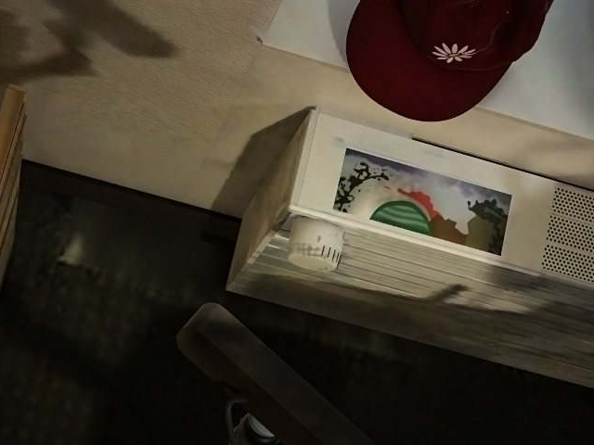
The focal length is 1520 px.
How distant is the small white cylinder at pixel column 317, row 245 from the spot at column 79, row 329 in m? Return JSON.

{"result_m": 0.65}

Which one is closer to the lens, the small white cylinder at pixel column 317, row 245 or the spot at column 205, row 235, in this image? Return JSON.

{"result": "small white cylinder at pixel column 317, row 245"}

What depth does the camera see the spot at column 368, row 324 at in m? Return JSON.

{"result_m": 2.16}

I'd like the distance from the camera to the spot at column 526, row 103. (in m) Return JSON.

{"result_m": 1.63}

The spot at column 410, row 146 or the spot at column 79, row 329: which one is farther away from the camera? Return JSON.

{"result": "spot at column 79, row 329"}

